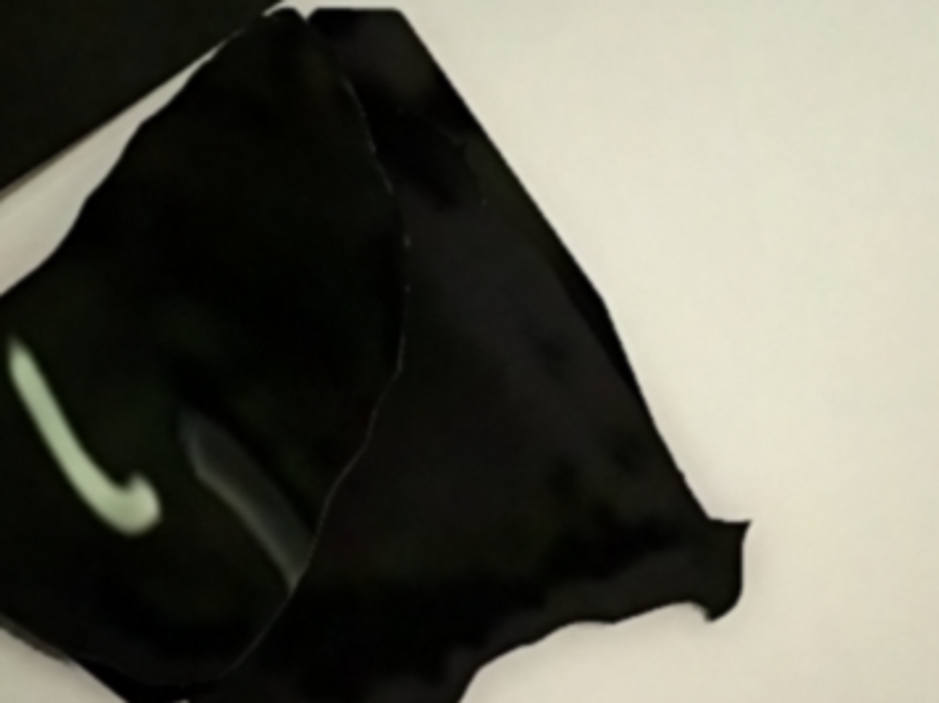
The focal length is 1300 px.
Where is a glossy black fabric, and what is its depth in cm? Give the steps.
Location: (59, 439)
Edge pixels: (59, 244), (327, 502)
Span in pixels = sqrt((327 - 59)^2 + (502 - 244)^2) = 372 px
Actual span ≈ 7.0 cm
Distance from the camera = focal length * actual span / span in pixels = 1300 * 7.0 / 372 = 24.5 cm
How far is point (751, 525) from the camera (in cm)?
29.3
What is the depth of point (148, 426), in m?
0.23
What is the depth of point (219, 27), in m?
1.18
